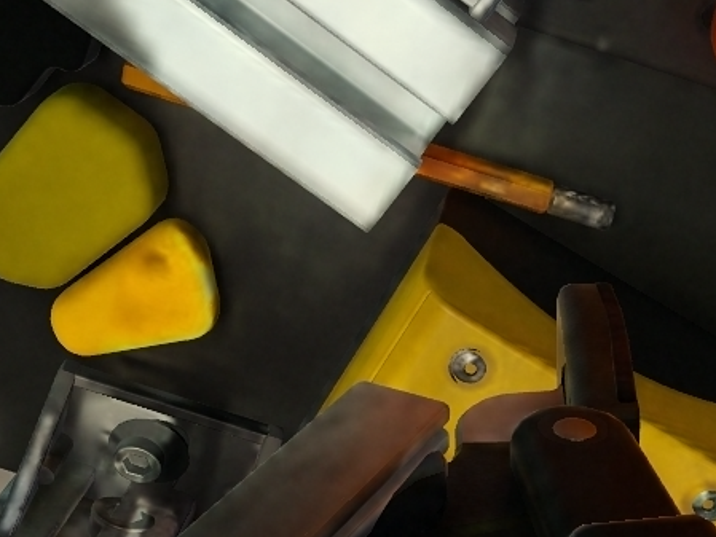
Operator: If I'm looking through this camera, how far away is the yellow toy at pixel column 115, row 300? Round it. Tell me briefly.
Robot: Looks like 28 cm.
Operator: Which has more distance from the camera: pixel column 56, row 193 or pixel column 552, row 337? Tell me briefly.
Robot: pixel column 56, row 193
Operator: What's the z-distance of pixel column 512, row 199 from the camera? Round it. Answer in a sentence.
Robot: Its depth is about 26 cm.
Operator: Does pixel column 327, row 497 appear closer to the camera than pixel column 206, row 333 in this picture? Write 1 for yes and 0 for no.
Robot: 1
Operator: I need the actual distance from pixel column 126, row 442 to pixel column 512, row 199, not the on-screen one. Round it. Tell me briefly.
Robot: Around 10 cm.
Operator: Now find how far pixel column 206, row 333 is from the yellow toy at pixel column 115, row 300. Round it. Answer in a sentence.
Robot: It comes to 2 cm.
Operator: Measure the straight-line distance from pixel column 56, row 193 to pixel column 552, row 337. Round it. Answer in a sentence.
Robot: That's roughly 10 cm.
Operator: Tell me the distance from the camera to pixel column 126, row 442. Round it. Tell me briefly.
Robot: Maybe 29 cm.
